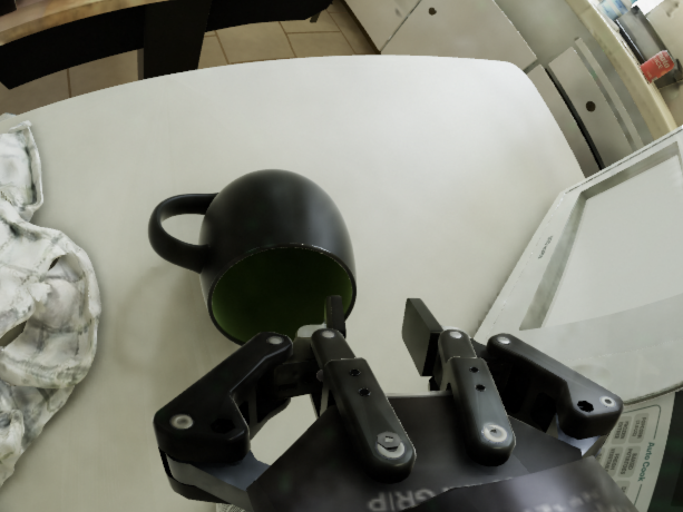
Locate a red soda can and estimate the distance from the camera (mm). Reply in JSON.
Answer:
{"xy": [659, 62], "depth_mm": 695}

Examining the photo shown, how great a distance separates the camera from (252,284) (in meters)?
0.282

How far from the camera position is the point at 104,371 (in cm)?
21.9

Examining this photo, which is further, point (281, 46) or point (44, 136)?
point (281, 46)

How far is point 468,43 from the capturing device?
1.110 metres

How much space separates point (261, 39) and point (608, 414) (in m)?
1.624

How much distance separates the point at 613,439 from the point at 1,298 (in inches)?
15.19

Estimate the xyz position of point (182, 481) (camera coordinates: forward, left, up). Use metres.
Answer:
(0.072, 0.038, -0.058)

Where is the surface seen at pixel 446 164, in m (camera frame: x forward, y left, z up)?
(0.438, -0.136, 0.116)

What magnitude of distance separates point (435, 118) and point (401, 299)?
10.32 inches

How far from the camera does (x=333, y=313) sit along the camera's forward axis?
14.7 centimetres

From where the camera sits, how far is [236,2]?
43.1cm

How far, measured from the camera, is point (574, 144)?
0.941 metres

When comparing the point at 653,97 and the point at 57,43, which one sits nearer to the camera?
the point at 57,43

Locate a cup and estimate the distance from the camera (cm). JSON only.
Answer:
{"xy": [264, 266], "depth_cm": 29.6}

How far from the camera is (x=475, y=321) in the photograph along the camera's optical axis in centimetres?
39.1

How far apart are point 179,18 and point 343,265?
46.3 cm

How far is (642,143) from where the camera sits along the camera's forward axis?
75.1 cm

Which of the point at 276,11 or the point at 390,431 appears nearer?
the point at 390,431
